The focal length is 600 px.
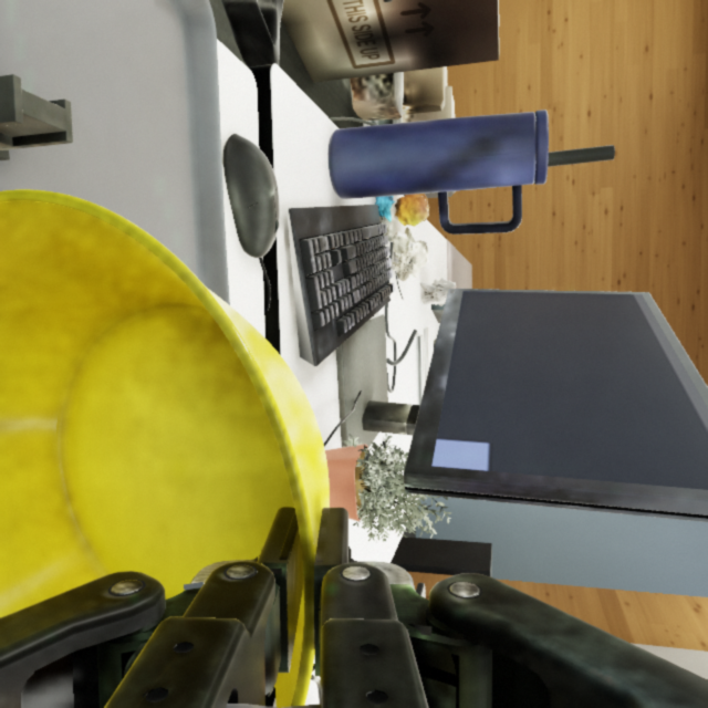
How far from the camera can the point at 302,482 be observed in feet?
0.400

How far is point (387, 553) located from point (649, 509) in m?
0.670

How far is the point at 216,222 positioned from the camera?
1.534 ft

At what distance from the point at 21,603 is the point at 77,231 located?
0.143 m

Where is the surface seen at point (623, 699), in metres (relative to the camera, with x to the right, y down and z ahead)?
(0.033, 0.043, 0.074)

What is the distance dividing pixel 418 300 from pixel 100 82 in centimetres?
127.7

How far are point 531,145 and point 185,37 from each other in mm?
430

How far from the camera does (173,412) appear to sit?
0.701 feet

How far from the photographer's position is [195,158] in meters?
0.461

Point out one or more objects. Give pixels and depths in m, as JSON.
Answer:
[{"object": "black keyboard", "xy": [339, 245], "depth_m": 0.740}, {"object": "potted plant", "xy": [355, 472], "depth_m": 0.675}, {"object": "dark blue tumbler", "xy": [439, 149], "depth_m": 0.738}, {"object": "black computer mouse", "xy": [253, 174], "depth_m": 0.521}, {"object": "orange-yellow lumpy ball", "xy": [417, 212], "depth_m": 1.214}, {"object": "crumpled whitish plastic bag", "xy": [404, 246], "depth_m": 1.225}]

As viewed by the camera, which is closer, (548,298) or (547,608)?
(547,608)

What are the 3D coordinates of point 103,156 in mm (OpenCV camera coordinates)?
(-151, -119, 359)

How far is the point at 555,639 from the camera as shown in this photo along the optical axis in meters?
0.085

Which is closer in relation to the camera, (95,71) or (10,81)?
(10,81)

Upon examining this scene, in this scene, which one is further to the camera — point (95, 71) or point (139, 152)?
point (139, 152)

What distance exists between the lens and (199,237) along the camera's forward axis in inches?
18.41

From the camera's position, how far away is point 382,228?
3.291 feet

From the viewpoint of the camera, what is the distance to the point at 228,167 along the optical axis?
1.694 feet
